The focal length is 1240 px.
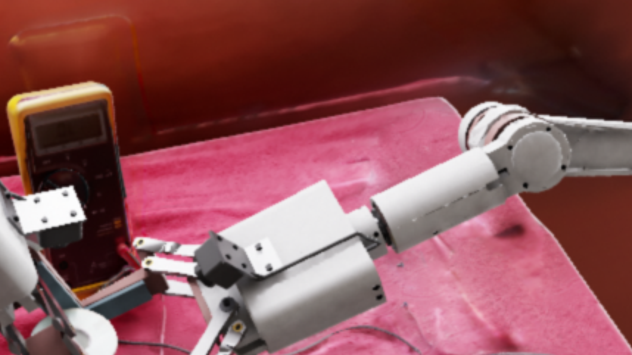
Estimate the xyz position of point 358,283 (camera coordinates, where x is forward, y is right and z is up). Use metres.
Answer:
(0.753, 0.026, -0.064)

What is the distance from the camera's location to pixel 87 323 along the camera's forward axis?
766 millimetres

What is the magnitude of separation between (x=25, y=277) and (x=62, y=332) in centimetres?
4.7

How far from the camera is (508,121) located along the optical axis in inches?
32.06

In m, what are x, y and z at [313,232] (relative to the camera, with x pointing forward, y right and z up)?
(0.776, -0.002, -0.034)

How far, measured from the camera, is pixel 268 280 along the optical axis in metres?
0.762

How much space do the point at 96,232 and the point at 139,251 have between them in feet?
0.811

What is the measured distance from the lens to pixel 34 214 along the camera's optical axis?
2.179 feet

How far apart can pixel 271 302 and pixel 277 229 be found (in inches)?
2.14

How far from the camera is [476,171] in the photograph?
2.567 ft

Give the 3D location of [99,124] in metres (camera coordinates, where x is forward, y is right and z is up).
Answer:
(1.031, -0.182, 0.045)

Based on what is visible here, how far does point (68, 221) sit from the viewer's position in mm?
663

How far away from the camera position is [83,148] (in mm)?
1028

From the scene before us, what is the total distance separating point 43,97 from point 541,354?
0.479 m

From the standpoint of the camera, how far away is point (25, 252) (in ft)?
2.136

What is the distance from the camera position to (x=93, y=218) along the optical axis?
104.1 cm
